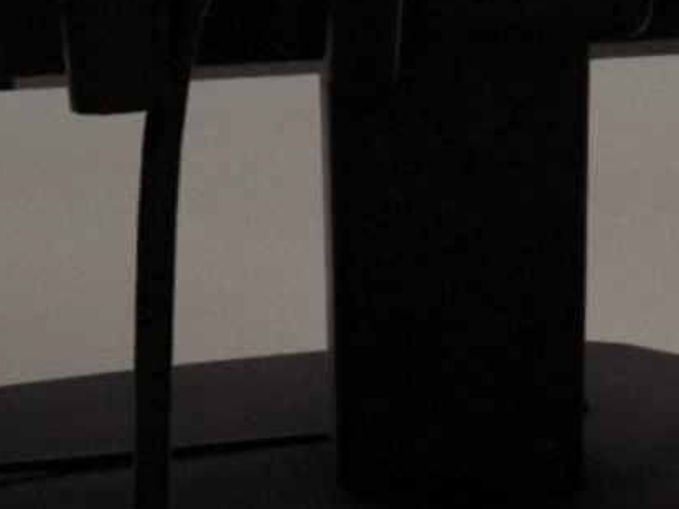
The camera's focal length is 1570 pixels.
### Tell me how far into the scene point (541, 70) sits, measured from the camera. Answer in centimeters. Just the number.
28.2

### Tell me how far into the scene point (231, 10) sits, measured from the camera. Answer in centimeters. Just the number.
28.1

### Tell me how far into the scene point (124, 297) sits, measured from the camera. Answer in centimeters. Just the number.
46.7

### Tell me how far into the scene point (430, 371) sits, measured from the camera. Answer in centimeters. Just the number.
29.5

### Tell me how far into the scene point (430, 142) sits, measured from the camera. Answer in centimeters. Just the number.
28.3

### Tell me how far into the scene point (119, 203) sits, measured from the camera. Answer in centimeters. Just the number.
57.7

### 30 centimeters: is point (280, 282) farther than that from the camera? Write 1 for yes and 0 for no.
1

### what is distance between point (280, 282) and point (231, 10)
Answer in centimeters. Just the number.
20.4

